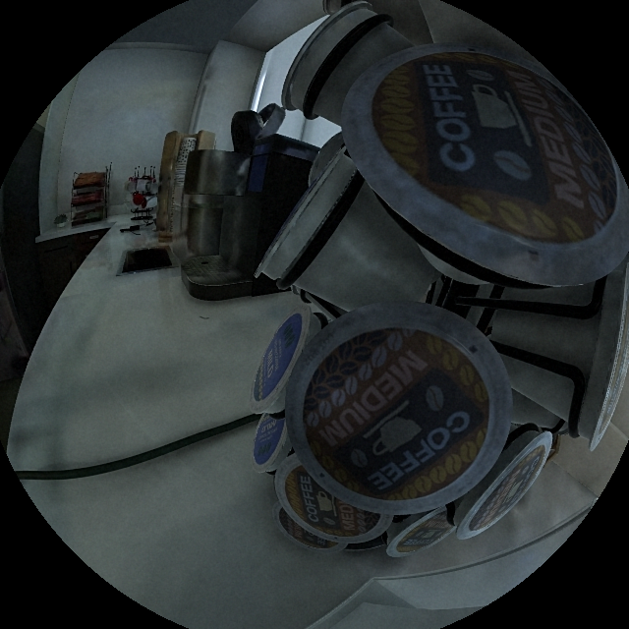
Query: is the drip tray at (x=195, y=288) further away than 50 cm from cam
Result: nope
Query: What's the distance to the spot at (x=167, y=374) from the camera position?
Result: 24.4 cm
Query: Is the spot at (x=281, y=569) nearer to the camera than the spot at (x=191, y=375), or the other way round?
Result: the spot at (x=281, y=569)
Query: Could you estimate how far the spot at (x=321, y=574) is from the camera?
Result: 9.4 cm
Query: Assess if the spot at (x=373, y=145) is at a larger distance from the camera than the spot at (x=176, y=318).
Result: nope
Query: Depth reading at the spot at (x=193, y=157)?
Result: 34.2 cm
